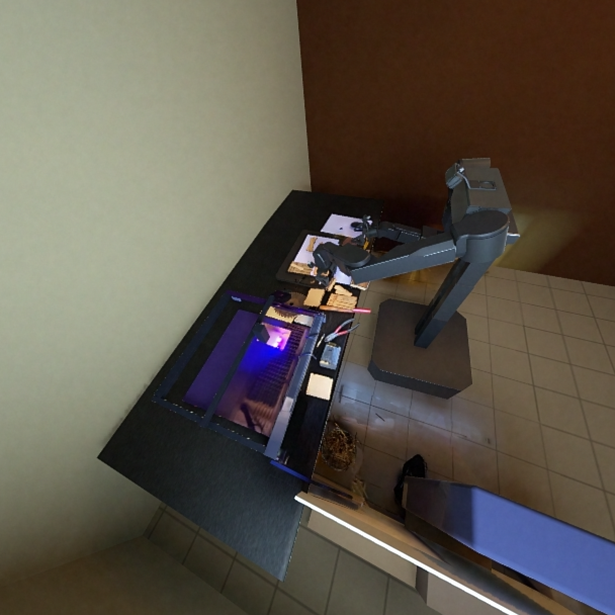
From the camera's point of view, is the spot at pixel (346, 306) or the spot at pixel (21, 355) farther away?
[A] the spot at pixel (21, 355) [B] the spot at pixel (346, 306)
B
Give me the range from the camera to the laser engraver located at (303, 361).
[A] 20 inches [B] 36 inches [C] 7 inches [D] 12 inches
B
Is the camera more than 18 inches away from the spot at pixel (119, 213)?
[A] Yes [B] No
A
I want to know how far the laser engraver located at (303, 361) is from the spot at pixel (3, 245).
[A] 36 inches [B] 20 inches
A
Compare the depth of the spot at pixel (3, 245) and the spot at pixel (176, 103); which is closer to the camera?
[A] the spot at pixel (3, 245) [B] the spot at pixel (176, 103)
A
